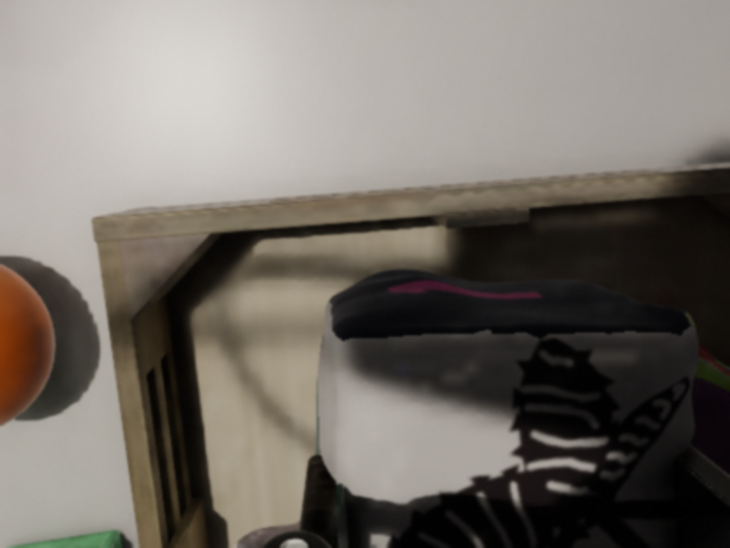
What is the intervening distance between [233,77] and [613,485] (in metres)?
0.223

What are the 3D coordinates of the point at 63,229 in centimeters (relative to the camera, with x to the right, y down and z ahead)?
(-13.1, -2.0, 29.9)

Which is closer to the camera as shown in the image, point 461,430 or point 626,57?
point 461,430

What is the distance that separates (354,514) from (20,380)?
174 millimetres

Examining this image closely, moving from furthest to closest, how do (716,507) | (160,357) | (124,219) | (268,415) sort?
(268,415), (160,357), (124,219), (716,507)

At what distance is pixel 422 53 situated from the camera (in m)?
0.292

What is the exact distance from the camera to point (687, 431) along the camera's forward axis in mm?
145

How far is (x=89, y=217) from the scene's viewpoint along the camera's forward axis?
0.298 metres

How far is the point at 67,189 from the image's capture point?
296 mm

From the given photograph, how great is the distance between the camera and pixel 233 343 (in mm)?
305

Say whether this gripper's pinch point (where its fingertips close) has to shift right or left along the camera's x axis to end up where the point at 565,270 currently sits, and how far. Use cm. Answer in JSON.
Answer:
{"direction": "right", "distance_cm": 5.9}

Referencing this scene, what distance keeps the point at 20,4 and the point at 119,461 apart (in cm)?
20.2

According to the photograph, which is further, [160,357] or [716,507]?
[160,357]

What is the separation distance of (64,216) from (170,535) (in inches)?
5.65

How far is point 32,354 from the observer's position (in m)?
0.260

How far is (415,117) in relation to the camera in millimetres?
296

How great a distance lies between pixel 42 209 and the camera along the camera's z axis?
297mm

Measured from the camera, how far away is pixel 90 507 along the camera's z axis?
31.9 cm

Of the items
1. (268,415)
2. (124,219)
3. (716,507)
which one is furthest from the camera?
(268,415)

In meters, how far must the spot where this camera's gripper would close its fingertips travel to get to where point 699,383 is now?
0.105

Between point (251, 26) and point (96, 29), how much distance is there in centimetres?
6.5

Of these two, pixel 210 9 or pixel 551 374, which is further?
pixel 210 9

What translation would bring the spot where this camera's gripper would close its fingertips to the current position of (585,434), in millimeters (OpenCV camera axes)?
(15, -15, -25)

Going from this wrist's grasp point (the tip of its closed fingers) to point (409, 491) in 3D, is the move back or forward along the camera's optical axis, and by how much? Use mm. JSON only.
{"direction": "back", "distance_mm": 27}

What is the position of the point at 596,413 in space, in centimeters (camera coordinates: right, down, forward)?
(4.7, 2.8, 13.9)

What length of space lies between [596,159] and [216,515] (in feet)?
0.775

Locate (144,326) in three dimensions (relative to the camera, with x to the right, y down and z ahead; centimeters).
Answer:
(-8.6, 2.0, 26.7)
